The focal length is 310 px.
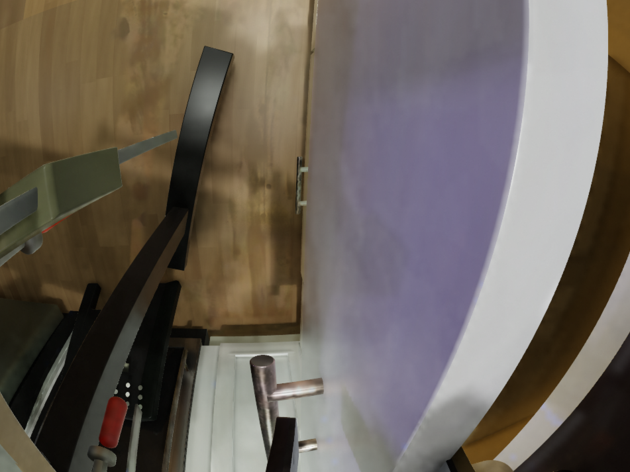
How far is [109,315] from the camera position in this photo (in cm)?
38.0

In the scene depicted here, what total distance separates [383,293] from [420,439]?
0.04 m

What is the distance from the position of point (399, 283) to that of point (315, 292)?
105 millimetres

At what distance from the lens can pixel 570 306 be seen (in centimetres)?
25.2

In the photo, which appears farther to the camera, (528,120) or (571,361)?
(571,361)

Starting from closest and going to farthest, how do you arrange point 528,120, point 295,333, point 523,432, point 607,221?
point 528,120, point 523,432, point 607,221, point 295,333

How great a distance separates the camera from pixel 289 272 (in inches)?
41.91

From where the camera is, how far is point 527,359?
275 millimetres

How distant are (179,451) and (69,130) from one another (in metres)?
1.00

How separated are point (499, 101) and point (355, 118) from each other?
0.06m

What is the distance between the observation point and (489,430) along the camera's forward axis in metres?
0.35

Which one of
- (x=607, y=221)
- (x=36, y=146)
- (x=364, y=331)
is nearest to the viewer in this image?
(x=364, y=331)

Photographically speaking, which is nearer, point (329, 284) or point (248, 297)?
point (329, 284)

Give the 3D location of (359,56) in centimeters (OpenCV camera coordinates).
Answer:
(1.3, -5.2, 7.7)

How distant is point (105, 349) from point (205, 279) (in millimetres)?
709

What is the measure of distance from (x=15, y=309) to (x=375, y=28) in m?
1.50

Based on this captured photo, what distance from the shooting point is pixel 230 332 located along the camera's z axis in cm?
114.0

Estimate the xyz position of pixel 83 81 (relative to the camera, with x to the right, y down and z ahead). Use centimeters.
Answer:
(-72.8, -47.5, 67.1)

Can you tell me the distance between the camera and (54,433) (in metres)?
0.19

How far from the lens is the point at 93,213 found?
33.62 inches

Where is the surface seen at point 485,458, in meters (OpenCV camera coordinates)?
(0.258, 0.345, 0.329)

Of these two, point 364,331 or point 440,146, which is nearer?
point 440,146

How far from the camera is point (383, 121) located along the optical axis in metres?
0.07
